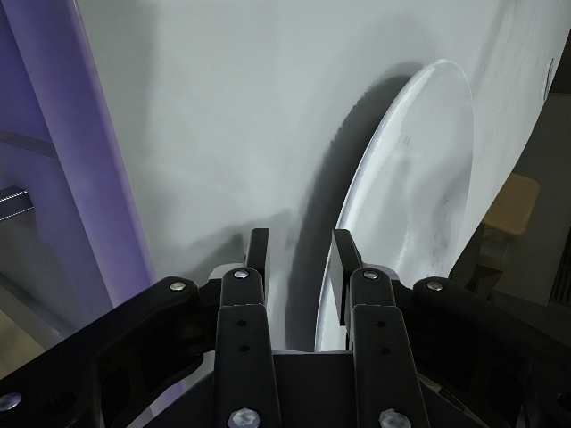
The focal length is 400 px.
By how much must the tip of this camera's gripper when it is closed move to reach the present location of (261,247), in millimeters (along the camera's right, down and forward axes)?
(-15, -3, -23)

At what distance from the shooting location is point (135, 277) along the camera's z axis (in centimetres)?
14.4

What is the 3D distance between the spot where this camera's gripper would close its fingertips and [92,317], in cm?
14.9

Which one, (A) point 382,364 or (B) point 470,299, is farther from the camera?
(B) point 470,299

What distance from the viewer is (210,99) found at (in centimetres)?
13.9

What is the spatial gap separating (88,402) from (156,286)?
42 millimetres

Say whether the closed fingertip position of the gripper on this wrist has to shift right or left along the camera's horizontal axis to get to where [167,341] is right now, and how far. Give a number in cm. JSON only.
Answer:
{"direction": "left", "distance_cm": 4.1}

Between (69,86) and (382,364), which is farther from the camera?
(69,86)

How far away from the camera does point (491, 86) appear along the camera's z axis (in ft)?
1.596

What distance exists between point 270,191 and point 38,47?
0.098 meters

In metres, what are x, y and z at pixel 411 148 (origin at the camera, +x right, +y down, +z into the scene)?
(0.093, -0.048, 0.297)

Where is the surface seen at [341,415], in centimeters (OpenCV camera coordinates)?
(1.0, 3.8, 7.6)

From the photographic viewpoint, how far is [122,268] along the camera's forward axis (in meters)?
0.147

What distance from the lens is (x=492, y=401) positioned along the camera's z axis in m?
0.101

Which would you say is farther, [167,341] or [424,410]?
[167,341]

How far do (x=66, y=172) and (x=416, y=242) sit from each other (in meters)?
0.301

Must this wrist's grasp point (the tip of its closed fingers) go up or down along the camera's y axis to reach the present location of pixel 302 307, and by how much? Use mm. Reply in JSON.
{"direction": "down", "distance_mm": 38}

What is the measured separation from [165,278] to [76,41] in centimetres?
6.8

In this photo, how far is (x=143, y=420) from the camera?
269 millimetres

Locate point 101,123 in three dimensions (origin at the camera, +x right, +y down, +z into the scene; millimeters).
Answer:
(-51, -25, 112)

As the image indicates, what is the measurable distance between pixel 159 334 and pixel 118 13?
9.1cm

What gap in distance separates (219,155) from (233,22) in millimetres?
46

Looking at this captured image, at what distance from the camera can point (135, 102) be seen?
0.383ft

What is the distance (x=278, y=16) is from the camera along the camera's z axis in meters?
0.157

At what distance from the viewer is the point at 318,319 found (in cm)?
19.1

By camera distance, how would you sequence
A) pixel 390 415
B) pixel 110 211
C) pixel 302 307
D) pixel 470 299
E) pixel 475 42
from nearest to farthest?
pixel 390 415 → pixel 470 299 → pixel 110 211 → pixel 302 307 → pixel 475 42

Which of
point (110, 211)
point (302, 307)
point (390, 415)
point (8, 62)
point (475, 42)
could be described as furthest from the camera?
point (475, 42)
